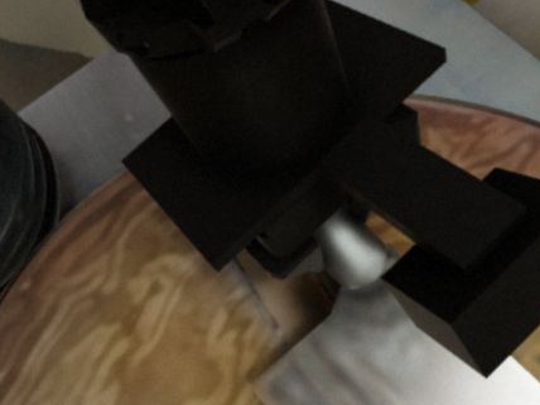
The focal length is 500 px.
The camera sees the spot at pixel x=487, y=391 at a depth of 22 cm.
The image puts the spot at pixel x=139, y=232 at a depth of 32 cm.
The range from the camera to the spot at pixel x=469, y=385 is 22 cm.
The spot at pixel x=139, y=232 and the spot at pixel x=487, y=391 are 21 cm apart.
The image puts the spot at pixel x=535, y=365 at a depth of 26 cm.
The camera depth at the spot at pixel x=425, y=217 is 12 cm.
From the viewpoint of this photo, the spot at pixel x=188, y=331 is 29 cm away.
